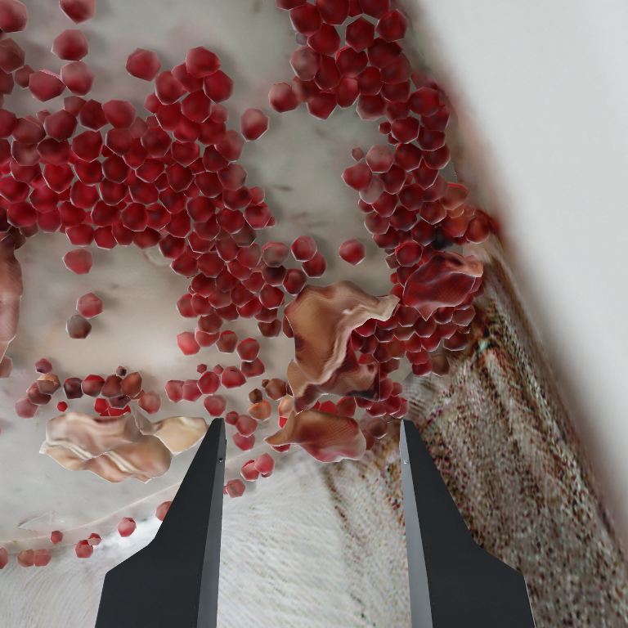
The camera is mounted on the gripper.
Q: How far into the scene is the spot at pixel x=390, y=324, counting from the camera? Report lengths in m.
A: ~0.146 m.
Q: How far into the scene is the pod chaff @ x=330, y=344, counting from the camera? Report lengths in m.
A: ~0.143 m.
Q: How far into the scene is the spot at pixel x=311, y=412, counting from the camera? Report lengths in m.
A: ~0.158 m.
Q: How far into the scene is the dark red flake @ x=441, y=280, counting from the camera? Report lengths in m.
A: ~0.136 m.
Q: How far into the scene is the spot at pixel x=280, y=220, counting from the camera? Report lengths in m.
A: ~0.132 m.
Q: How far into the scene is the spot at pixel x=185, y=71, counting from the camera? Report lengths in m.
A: ~0.110 m.
